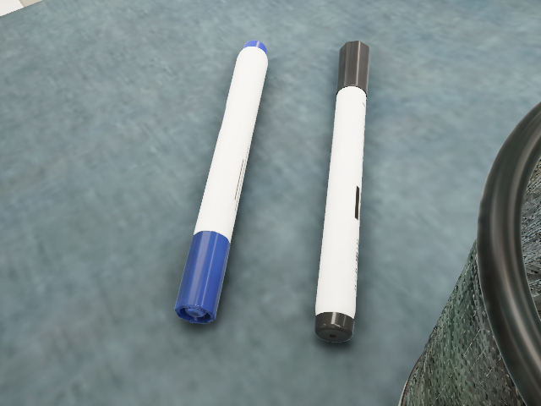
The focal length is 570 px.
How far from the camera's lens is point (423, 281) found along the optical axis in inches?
8.54

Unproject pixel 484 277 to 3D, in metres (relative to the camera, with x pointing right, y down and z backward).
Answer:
(0.028, 0.010, -0.074)

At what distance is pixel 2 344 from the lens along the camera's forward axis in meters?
0.211

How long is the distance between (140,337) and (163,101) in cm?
12.5

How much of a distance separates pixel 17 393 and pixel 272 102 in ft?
0.548

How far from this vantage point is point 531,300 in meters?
0.070

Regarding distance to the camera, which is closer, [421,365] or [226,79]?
[421,365]

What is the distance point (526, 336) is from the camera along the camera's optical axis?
6.7cm

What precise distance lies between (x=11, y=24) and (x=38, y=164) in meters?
0.116

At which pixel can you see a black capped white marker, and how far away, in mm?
[340, 185], 229 mm

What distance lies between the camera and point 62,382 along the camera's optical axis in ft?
0.660

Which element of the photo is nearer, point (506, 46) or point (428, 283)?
point (428, 283)

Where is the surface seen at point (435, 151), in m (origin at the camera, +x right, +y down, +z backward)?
(0.074, -0.023, -0.255)

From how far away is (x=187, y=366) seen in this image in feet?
0.663

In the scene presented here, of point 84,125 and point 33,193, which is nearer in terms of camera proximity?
point 33,193

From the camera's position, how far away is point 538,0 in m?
0.316

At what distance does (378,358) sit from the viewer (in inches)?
7.87

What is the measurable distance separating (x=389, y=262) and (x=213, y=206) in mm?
72

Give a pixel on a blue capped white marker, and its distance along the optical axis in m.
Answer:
[244, 107], 0.257 m
